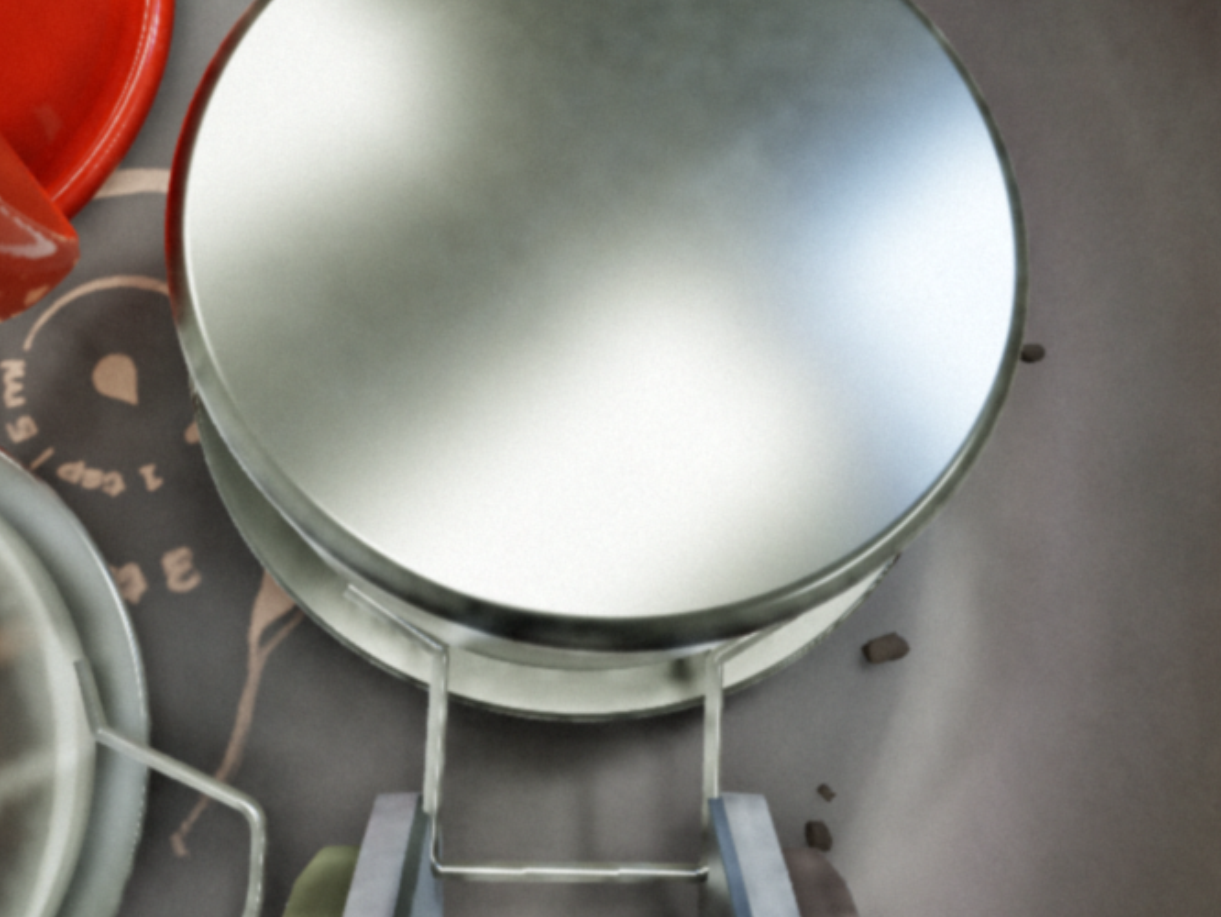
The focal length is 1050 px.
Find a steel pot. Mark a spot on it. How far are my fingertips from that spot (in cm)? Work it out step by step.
Where the fingertips would meet: pixel (570, 867), depth: about 12.2 cm
Steel pot: pixel (506, 431), depth: about 9.6 cm
Ahead = object depth - fingertip depth = 9.6 - 12.2 = -2.6 cm
Right of the fingertips: about -0.6 cm
Down from the fingertips: about -5.2 cm
Distance = sqrt(ahead^2 + right^2 + down^2) = sqrt((-2.6)^2 + (-0.6)^2 + (-5.2)^2) = 5.8 cm
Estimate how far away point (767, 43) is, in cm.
11.2
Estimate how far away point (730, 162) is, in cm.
10.7
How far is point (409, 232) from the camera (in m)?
0.101
